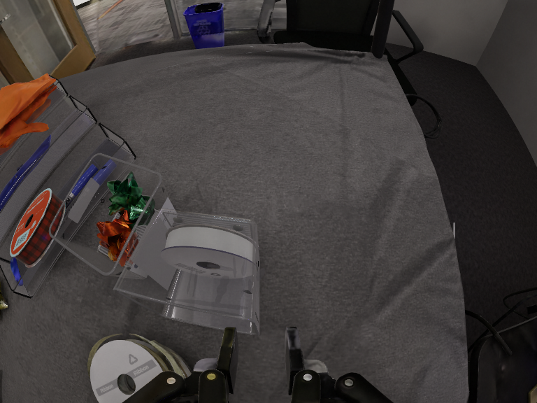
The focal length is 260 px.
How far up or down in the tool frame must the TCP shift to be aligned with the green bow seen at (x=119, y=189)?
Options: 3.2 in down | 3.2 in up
3.2 in up
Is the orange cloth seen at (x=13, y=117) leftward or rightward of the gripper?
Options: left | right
left
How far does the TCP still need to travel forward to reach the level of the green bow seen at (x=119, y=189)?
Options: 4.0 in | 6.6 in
4.0 in
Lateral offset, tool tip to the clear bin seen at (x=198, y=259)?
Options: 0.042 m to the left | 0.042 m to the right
0.042 m to the left
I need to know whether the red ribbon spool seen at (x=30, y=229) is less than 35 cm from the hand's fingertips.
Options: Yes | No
Yes
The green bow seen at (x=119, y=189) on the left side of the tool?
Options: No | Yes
Yes
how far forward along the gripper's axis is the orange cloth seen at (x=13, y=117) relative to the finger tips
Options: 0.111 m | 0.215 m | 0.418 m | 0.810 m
0.111 m
